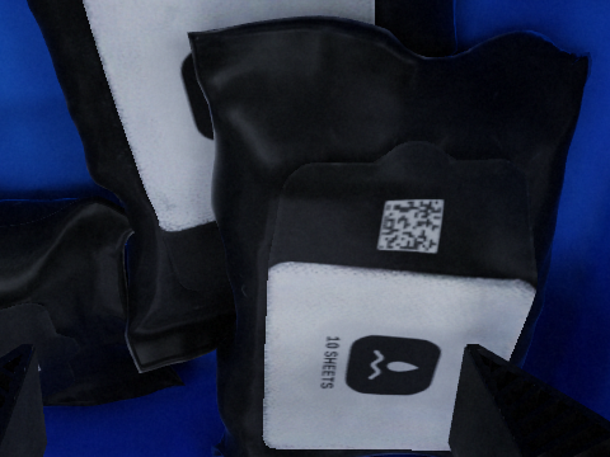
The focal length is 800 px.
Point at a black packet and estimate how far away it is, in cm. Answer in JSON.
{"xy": [428, 215], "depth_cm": 15.9}
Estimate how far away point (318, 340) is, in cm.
18.2
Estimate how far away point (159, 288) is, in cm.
20.1
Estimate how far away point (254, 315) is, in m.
0.180
